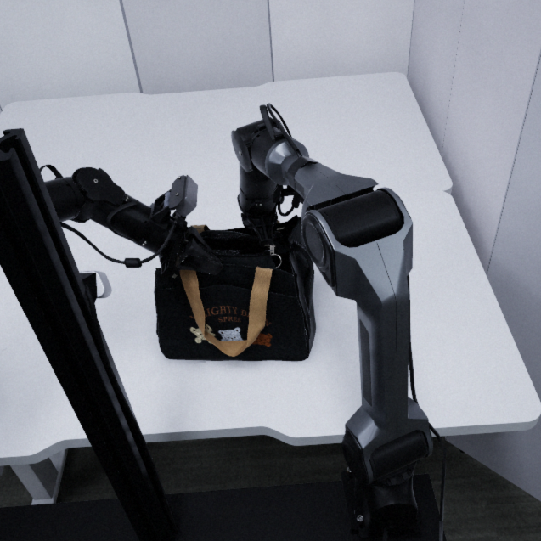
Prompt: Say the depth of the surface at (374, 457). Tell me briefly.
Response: Close to 0.699 m.

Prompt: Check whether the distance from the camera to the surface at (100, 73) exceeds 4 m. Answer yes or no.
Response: No.

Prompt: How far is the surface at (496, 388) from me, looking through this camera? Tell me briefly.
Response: Approximately 0.969 m.

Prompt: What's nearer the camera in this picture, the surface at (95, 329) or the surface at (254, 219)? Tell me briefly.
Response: The surface at (95, 329) sits closer.

